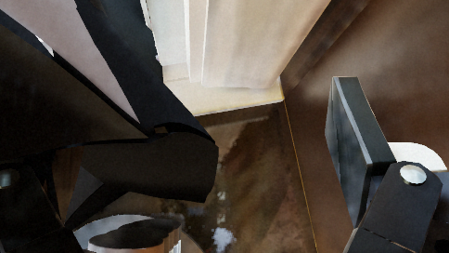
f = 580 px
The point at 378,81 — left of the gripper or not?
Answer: No
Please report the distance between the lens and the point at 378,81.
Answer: 13.4 inches
